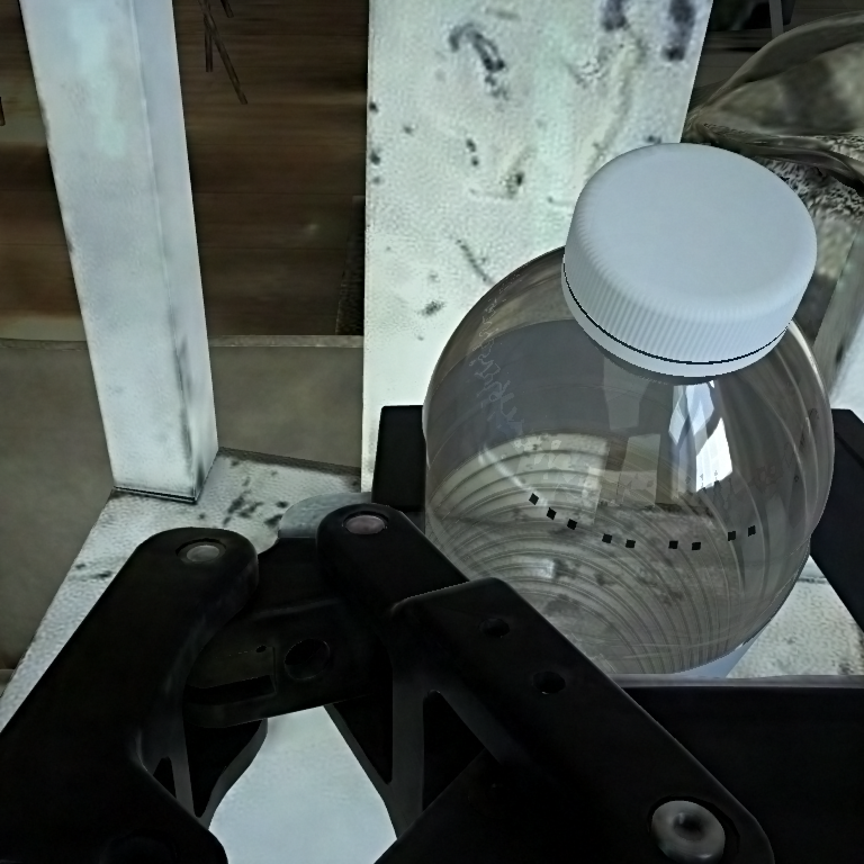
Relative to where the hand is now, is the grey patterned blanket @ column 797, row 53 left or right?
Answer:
Right, that's it.
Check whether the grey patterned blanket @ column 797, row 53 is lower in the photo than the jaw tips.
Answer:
No.
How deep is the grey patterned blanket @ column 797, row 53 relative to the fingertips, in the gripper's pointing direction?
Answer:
37.9 centimeters ahead.
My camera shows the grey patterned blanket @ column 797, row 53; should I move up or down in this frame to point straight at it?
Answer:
That's a move up.
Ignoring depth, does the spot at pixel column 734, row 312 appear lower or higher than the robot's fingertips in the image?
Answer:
The spot at pixel column 734, row 312 is higher in the image.
